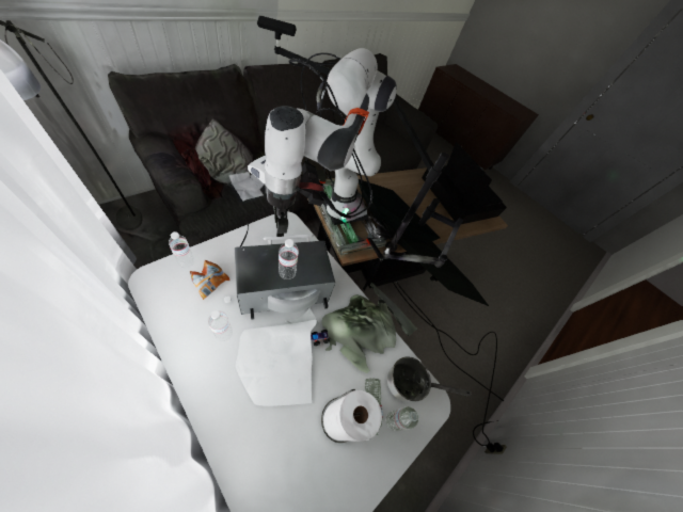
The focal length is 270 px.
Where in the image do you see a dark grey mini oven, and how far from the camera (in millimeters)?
(317, 275), 1040 millimeters

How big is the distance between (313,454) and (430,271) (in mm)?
948

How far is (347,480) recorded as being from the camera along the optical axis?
873 mm

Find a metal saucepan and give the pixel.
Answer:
(407, 363)

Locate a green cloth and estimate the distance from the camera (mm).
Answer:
(371, 320), 1150 mm

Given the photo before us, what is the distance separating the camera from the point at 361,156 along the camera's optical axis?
3.706ft

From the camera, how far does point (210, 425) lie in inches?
34.76

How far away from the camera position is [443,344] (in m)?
2.031

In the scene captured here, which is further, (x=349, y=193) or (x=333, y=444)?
(x=349, y=193)

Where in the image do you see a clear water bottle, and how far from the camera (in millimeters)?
[186,261], 1130 millimeters

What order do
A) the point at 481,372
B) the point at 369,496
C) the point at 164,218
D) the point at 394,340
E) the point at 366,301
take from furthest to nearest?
1. the point at 164,218
2. the point at 481,372
3. the point at 366,301
4. the point at 394,340
5. the point at 369,496

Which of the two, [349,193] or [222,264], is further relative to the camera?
[349,193]

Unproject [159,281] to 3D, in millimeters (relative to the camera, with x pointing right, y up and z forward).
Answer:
(-743, -102, 1115)

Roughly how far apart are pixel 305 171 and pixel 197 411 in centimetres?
84.3

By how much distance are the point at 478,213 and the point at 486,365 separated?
113.6 centimetres

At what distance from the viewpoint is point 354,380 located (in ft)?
3.443

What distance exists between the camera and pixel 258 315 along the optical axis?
44.01 inches

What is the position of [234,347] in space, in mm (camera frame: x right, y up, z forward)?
(-404, -344, 1030)

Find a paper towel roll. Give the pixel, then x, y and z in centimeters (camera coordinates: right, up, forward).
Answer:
(339, 429), at (-0.4, -46.6, 73.4)

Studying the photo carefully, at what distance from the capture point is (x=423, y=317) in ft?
6.970

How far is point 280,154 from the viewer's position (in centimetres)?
57.6

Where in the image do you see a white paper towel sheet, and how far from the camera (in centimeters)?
(273, 349), 105.0 centimeters

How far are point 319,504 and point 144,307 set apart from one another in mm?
909
